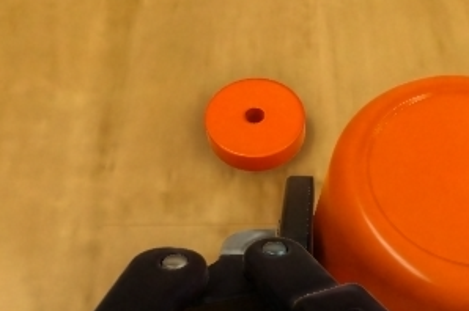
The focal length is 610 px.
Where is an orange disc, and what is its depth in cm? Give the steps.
Position in the image: (266, 109)
Endpoints: (204, 124), (304, 124)
Size in pixels = 304 - 204 = 100 px
Real size ≈ 3.6 cm
Depth = focal length * real size / size in pixels = 610 * 3.6 / 100 = 22.0 cm
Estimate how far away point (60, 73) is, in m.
0.245
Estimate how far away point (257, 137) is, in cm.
21.8
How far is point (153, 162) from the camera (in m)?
0.224
